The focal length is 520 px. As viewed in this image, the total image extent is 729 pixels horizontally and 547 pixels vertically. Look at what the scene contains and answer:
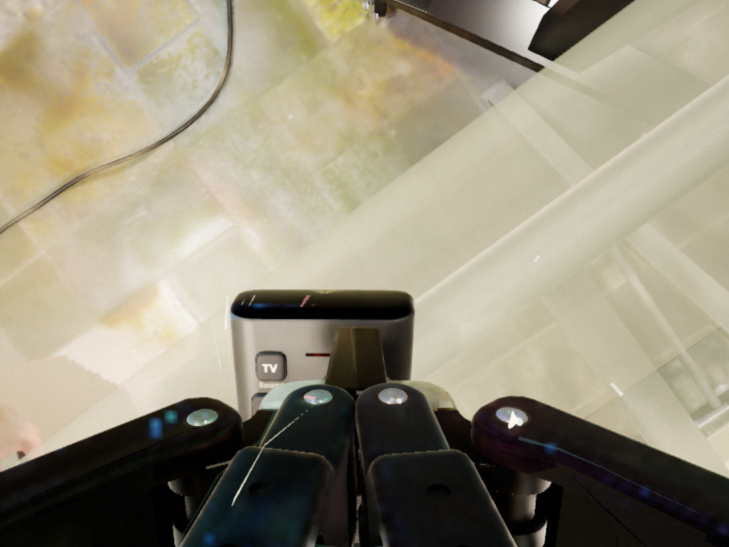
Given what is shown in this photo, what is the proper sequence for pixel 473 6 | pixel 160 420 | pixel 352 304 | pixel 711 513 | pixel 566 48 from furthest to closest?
pixel 473 6
pixel 566 48
pixel 352 304
pixel 160 420
pixel 711 513

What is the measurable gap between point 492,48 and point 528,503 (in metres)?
0.814

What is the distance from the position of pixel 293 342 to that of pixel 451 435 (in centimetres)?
6.2

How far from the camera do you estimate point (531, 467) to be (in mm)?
74

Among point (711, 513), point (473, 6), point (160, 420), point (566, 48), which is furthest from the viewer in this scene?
point (473, 6)

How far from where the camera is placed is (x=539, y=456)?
7.3 cm

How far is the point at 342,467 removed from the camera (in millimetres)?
74

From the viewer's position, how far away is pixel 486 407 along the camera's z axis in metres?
0.083

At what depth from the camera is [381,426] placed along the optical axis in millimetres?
77

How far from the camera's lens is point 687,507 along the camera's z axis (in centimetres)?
6.1

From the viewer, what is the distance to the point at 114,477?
6.9 centimetres

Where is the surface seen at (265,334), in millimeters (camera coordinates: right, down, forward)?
(-26, 16, 138)

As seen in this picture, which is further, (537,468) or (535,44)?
(535,44)

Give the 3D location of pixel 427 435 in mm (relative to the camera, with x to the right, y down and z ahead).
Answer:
(9, 23, 75)

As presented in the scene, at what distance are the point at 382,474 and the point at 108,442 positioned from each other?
1.62 inches

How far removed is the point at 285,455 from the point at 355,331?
0.063m

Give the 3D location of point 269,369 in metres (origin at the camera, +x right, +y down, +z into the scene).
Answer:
(-0.025, 0.025, 0.138)

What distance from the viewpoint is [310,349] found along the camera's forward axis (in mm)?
138

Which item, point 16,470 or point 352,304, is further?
point 352,304

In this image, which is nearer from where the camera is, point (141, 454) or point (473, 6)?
point (141, 454)

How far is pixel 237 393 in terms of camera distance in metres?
0.144

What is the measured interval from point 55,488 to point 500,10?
0.843m

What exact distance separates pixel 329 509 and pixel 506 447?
0.027 meters
